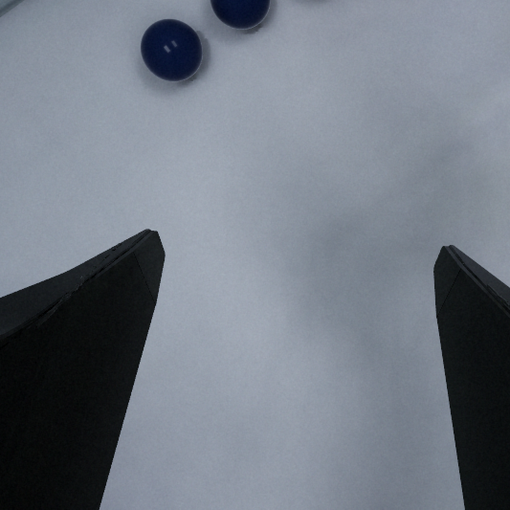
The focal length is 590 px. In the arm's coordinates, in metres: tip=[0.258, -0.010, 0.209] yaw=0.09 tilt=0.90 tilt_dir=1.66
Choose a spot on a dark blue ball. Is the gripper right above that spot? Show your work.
Dark blue ball: pixel (232, 3)
Going straight down, the gripper lands at: (310, 211)
Gap right in the image ≈ -0.048 m
Gap up in the image ≈ 0.110 m
Image right, in the arm's axes = (cos(yaw), sin(yaw)) = (cos(0.09), sin(0.09)) = (0.996, 0.090)
Image up, in the arm's axes = (-sin(yaw), cos(yaw)) = (-0.090, 0.996)
Move = gap right × image right + gap up × image up = -0.048 × (0.996, 0.090) + 0.110 × (-0.090, 0.996) = (-0.058, 0.105) m
Goal = tip + move = (0.258, -0.010) + (-0.058, 0.105) = (0.200, 0.095) m
Distance to move = √((-0.058)² + 0.105²) = 0.120 m
Lined up (within 0.02 m)? 0.120 ≥ 0.02, so no
